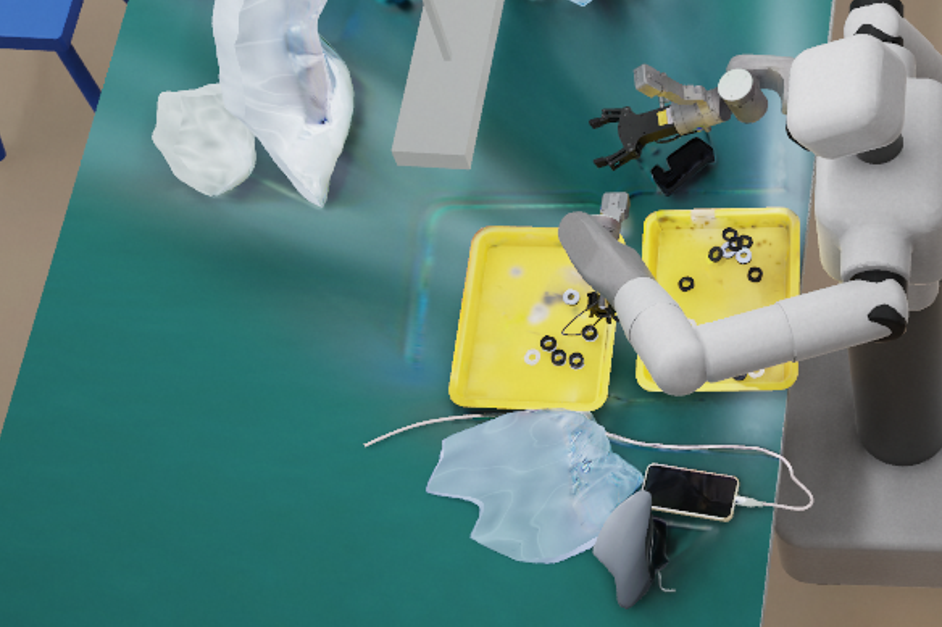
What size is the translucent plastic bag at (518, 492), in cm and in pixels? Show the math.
True size ≈ 27.1 cm
Endpoints: (471, 538), (595, 418)
Apparent size = sqrt((595 - 471)^2 + (538 - 418)^2) = 173 px
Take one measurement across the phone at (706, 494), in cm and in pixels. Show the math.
True size ≈ 19.1 cm
Endpoints: (643, 484), (762, 504)
Apparent size = sqrt((762 - 643)^2 + (504 - 484)^2) = 121 px
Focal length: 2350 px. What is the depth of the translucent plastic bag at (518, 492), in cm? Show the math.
Distance = focal length * true size / apparent size = 2350 * 27.1 / 173 = 368.1 cm
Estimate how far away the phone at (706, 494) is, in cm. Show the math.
Distance = focal length * true size / apparent size = 2350 * 19.1 / 121 = 371.0 cm
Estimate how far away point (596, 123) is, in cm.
391.3
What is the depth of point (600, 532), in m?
3.664
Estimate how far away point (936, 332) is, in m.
3.814
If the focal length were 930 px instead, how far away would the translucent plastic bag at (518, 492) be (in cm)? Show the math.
Distance = focal length * true size / apparent size = 930 * 27.1 / 173 = 145.7 cm
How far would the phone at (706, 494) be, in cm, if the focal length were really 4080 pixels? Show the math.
Distance = focal length * true size / apparent size = 4080 * 19.1 / 121 = 644.0 cm
